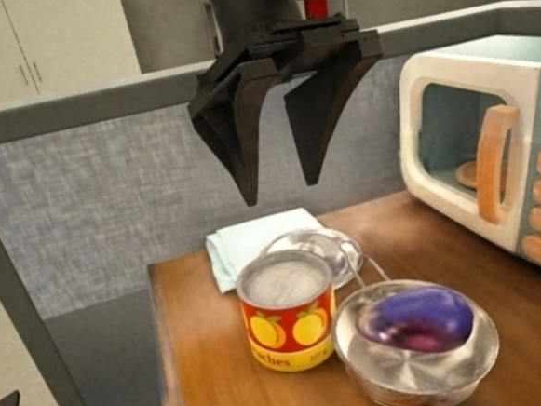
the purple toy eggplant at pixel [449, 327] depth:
250 millimeters
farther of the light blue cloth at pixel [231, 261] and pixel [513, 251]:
the light blue cloth at pixel [231, 261]
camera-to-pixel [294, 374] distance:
278 millimeters
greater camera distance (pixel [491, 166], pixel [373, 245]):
pixel [373, 245]
